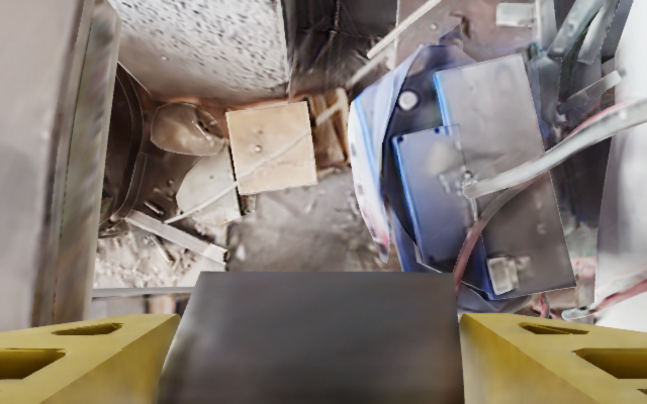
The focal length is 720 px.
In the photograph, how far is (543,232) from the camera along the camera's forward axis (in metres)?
0.637

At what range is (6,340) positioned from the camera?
0.210ft

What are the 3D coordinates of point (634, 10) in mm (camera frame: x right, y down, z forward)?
(309, -191, 715)

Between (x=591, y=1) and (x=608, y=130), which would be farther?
(x=591, y=1)

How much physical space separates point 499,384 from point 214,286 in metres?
0.036

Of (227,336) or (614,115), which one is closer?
(227,336)

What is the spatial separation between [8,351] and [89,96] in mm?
208

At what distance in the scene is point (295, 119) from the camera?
3.311 feet

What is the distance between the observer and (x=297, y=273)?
9.0cm

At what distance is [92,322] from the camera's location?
2.89 inches

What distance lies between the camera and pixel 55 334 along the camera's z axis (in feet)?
0.224

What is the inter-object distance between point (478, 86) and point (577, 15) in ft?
0.520

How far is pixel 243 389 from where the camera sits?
7.1cm

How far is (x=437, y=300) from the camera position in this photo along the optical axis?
0.085 meters

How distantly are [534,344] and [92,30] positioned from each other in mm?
223

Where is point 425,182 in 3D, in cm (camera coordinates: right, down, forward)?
(8.9, -1.7, 63.3)

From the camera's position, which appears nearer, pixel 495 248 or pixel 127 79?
pixel 495 248
